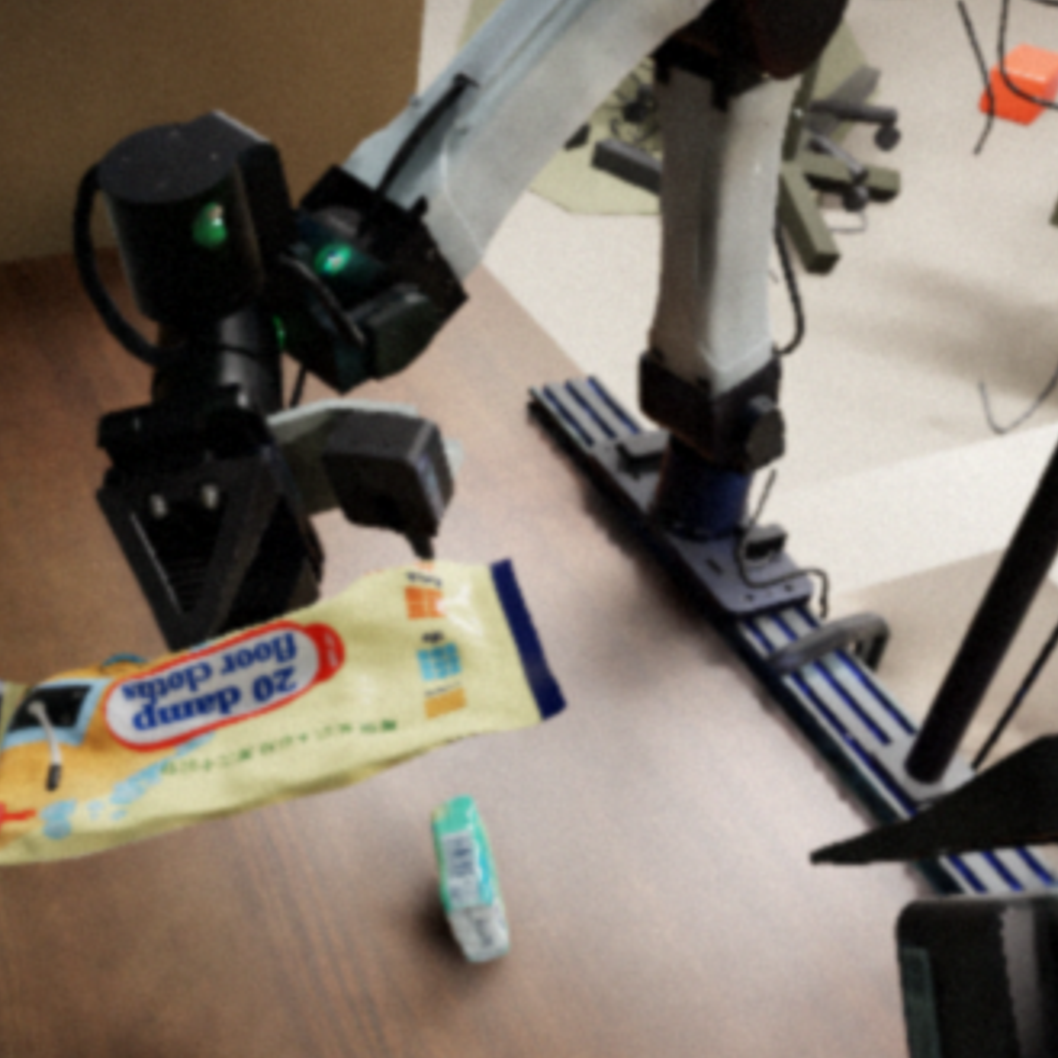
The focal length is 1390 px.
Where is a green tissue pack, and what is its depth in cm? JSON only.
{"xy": [487, 934], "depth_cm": 72.1}
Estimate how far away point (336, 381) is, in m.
0.617
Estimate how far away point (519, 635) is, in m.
0.462
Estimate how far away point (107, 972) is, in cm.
72.6
